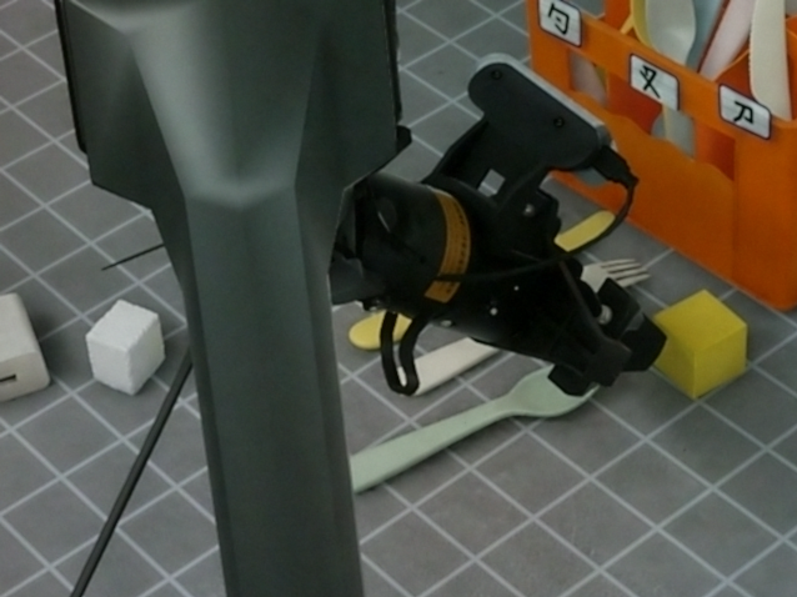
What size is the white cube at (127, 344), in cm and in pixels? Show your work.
True size ≈ 4.8 cm
Opposite edges: (97, 379), (155, 313)
Size in pixels = √((155 − 97)² + (379 − 313)²) = 88 px
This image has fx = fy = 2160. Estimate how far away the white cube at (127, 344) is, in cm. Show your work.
Depth = focal length × true size / size in pixels = 2160 × 4.8 / 88 = 117.8 cm
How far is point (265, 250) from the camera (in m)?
0.597
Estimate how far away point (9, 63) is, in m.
1.362
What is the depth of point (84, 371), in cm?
116.4
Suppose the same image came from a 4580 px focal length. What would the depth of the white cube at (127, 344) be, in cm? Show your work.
Depth = focal length × true size / size in pixels = 4580 × 4.8 / 88 = 249.8 cm
